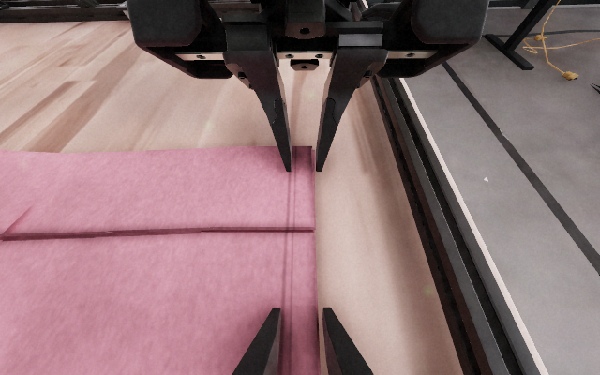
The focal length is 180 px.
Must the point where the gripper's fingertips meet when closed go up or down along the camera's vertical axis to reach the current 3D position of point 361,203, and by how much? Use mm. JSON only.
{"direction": "up", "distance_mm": 55}

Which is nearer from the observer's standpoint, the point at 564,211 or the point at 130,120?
the point at 130,120

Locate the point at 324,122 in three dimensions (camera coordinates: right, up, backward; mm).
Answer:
(17, 44, -118)

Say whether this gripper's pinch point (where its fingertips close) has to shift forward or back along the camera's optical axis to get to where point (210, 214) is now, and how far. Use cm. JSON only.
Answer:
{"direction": "forward", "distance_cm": 3.0}

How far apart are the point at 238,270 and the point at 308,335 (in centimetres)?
5.1

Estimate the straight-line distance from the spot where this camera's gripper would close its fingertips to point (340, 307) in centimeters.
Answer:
2.5

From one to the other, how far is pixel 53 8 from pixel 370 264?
2.280ft

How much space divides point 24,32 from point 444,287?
742 millimetres

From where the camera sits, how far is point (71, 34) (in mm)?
327

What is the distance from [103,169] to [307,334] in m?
0.200

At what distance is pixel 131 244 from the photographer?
4.53 inches

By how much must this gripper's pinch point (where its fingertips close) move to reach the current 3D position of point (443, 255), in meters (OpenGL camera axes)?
(0.081, 0.029, -0.006)

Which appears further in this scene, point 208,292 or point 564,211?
point 564,211

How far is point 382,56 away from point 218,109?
6.83 inches

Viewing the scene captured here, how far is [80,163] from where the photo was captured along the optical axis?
0.153 m

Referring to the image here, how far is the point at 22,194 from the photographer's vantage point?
13.4cm

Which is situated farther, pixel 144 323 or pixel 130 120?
pixel 130 120

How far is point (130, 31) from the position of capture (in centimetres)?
32.5

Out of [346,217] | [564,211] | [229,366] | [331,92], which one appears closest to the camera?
[229,366]

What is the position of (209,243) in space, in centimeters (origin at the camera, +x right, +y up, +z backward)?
(-5.8, -3.6, -11.4)

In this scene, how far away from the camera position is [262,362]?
6.4 cm

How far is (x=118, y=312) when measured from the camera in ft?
0.317

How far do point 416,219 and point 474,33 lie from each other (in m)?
0.106

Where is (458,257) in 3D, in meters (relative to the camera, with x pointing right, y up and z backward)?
(0.086, -0.038, -0.096)

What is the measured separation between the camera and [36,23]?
36.0cm

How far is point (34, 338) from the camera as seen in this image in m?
0.092

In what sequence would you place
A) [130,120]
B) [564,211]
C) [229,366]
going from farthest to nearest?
[564,211]
[130,120]
[229,366]
